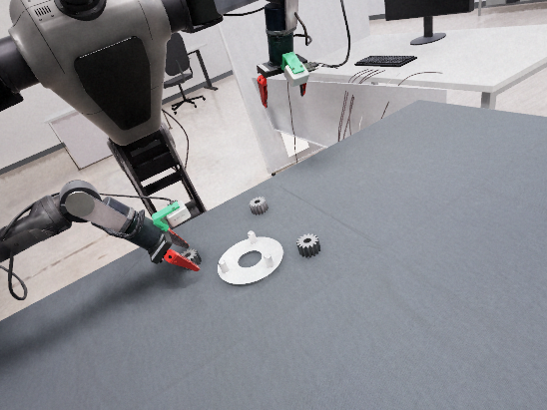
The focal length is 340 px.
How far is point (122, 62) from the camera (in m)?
0.737
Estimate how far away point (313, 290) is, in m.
0.583
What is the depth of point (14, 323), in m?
0.763
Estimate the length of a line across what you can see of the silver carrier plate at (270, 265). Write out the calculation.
Actual span ≈ 13.8 cm
Edges: (225, 283), (275, 240)
Span in pixels = √((275 - 225)² + (283 - 240)²) = 66 px
